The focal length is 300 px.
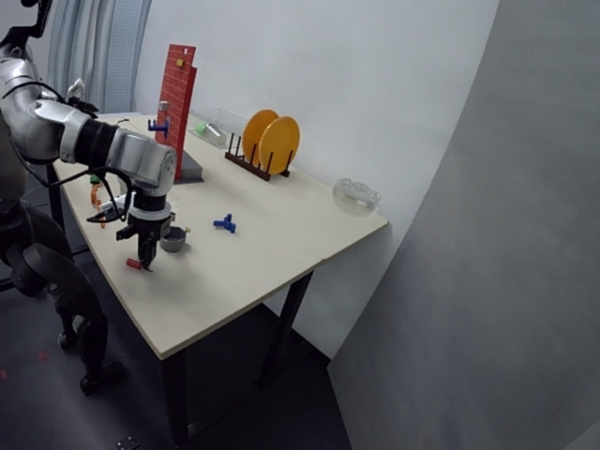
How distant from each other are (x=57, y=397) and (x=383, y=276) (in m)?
1.310

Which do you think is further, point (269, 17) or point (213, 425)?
point (269, 17)

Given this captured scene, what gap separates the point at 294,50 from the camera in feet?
3.336

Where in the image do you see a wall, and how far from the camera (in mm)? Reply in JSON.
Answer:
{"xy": [176, 78], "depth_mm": 679}

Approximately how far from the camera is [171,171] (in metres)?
0.388

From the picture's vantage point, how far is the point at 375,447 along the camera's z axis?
2.661 feet

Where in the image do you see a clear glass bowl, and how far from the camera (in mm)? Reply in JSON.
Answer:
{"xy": [355, 195], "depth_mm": 974}

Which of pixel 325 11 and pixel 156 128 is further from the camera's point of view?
pixel 325 11

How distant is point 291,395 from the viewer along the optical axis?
111.0cm

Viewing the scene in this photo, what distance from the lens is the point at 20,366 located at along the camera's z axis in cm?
73.1

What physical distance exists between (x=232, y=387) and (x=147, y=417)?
0.370 metres

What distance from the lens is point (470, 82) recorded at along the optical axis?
0.687m

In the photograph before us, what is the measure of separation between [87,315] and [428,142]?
109.9 centimetres

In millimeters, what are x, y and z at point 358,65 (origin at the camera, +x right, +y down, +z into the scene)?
(194, -529, 884)

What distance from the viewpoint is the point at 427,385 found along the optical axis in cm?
67.4

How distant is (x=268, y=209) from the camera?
2.555 ft

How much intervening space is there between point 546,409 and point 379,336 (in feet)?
2.099

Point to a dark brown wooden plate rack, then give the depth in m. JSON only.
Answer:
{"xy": [254, 171], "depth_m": 0.952}

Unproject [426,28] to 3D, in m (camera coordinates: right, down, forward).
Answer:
(0.380, -0.592, 0.714)

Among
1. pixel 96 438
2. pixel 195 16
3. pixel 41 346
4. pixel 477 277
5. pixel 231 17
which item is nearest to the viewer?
pixel 477 277
